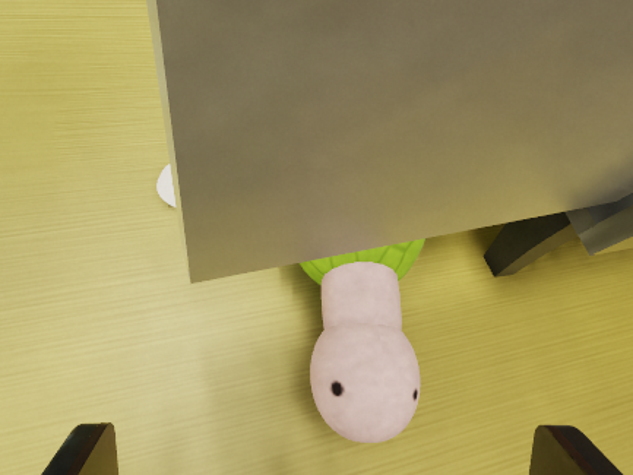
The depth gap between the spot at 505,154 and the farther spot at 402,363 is 0.086 meters.
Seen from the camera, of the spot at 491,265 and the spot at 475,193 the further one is the spot at 491,265.
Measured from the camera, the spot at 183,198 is 0.116 meters away.
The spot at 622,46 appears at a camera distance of 0.110 meters.
